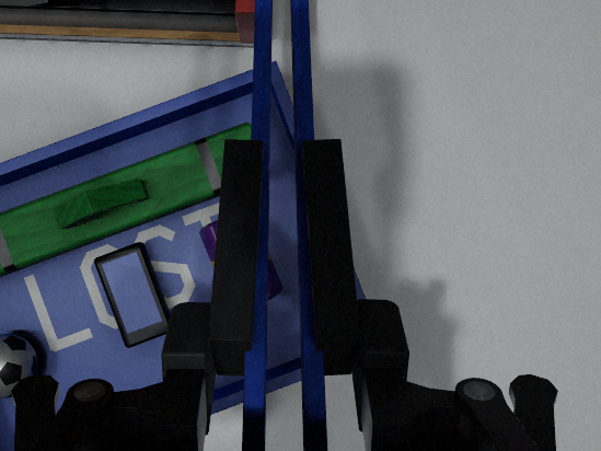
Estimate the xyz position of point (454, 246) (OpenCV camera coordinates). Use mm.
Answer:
(57, 8, 304)

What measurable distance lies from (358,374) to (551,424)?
3.8 cm

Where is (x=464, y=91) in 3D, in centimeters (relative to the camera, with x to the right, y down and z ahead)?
(6.1, -5.0, 30.4)

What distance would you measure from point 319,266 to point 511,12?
18.7 cm

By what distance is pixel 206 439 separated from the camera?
300 mm

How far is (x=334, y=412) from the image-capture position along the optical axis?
30.2cm

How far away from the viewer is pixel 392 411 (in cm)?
13.5

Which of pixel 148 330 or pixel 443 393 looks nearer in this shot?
pixel 443 393

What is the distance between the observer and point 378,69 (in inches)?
11.93

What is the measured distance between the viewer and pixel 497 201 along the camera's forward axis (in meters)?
0.305

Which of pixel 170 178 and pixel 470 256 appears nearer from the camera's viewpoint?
pixel 170 178

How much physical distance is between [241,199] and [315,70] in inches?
5.88

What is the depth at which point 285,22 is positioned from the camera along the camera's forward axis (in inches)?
11.88

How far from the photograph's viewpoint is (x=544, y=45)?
12.02 inches

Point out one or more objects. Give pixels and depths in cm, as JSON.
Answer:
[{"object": "football", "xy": [9, 366], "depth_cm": 27.3}, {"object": "case", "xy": [59, 216], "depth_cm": 26.4}, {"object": "phone", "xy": [131, 291], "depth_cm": 28.7}]

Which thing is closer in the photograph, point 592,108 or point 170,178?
point 170,178

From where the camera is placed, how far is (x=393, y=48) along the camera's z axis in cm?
30.3

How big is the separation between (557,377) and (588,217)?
6.0 cm
